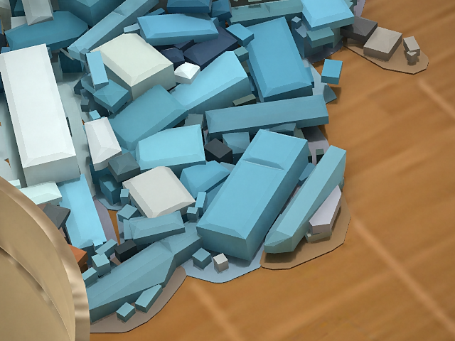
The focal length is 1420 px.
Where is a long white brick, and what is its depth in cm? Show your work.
Location: (38, 160)
Edges: (12, 122), (63, 109)
Span in pixels = √((63 − 12)² + (122 − 109)²) = 53 px
Physical span ≈ 1.7 cm
Distance from the camera = focal length × physical span ÷ span in pixels = 1420 × 1.7 ÷ 53 = 45.5 cm
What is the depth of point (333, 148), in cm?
45.9
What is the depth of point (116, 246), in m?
0.44
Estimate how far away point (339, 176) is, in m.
0.46
